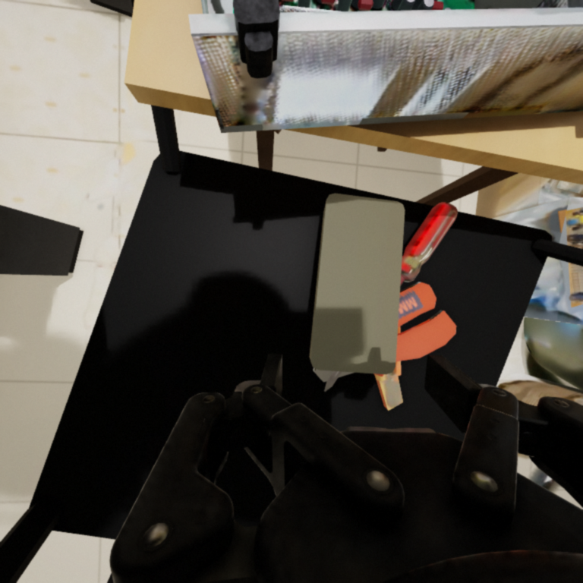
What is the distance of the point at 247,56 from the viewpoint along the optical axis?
9.3cm

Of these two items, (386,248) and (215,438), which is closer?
(215,438)

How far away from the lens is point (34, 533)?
23.7cm

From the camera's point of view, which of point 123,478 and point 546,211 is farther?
point 546,211

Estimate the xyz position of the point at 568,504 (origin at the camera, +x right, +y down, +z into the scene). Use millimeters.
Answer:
(68, 52, 62)

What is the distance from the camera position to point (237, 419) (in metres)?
0.099

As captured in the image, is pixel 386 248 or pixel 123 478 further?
pixel 123 478

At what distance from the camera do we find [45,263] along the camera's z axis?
1.689 feet

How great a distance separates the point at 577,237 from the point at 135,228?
68.1cm

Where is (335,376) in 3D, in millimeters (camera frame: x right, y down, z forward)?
(45, 85, 254)

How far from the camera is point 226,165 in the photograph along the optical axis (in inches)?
10.52

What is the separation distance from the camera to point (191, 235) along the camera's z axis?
26.7 cm

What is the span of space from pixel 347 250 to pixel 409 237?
97 millimetres

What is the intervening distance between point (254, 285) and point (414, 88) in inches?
7.98

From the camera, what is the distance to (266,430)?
10.6 cm

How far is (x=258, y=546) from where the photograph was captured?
56 mm

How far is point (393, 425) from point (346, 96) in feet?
1.053
